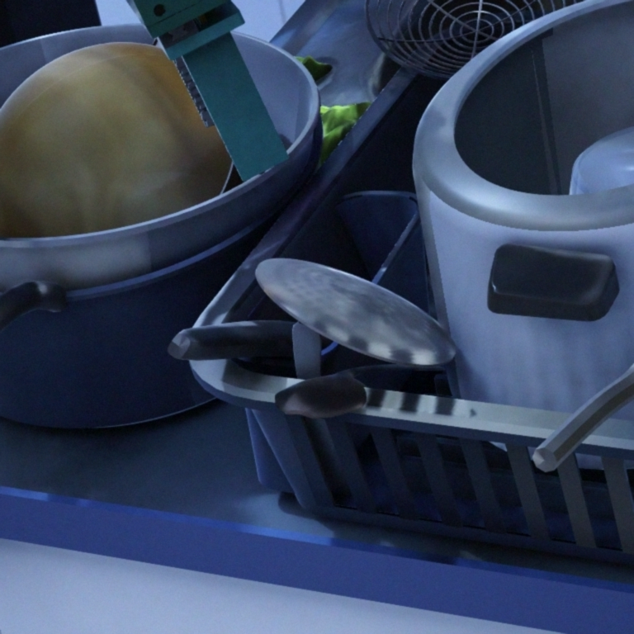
farther from camera (the grey rod at x=607, y=404 vs the spot at x=345, y=226) = spot at x=345, y=226
the black handled utensil at x=204, y=346 depth (from camera) (centimetres) = 93.7
sensor-to-slotted skimmer at x=393, y=329 distance (centimetres) = 96.4
the spot at x=517, y=538 z distance from camera (centimetres) = 100.4
depth to the spot at x=220, y=2 (centimetres) = 90.5
the spot at x=27, y=3 vs the spot at x=8, y=335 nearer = spot at x=8, y=335
the grey rod at x=607, y=404 distance from the black handled utensil at x=204, y=346 (centimetres) = 28.2
